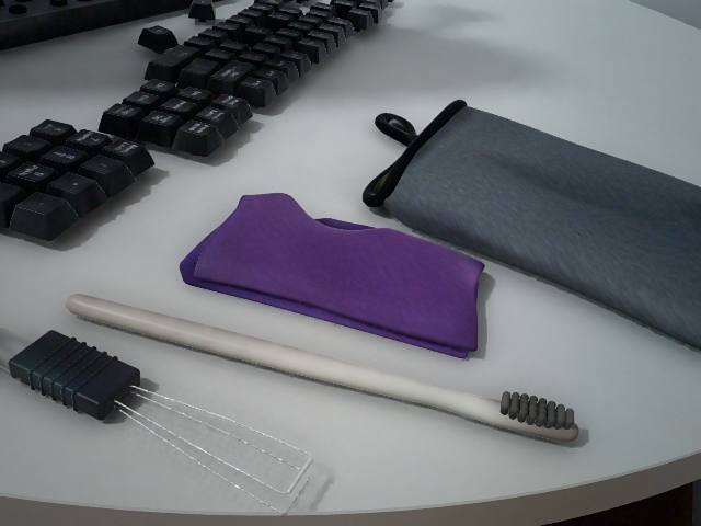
Q1. What's the camera's distance to the white toothbrush seen at [543, 422]? Tell me briefly.
A1. Its depth is about 21.7 cm.

Q2. What's the camera's distance to the purple cloth seen at [321, 269]? Tell me briefly.
A2. Its depth is about 27.0 cm.

Q3. What's the camera's distance to point [273, 84]? Tell me briefly.
A3. Its depth is about 40.3 cm.

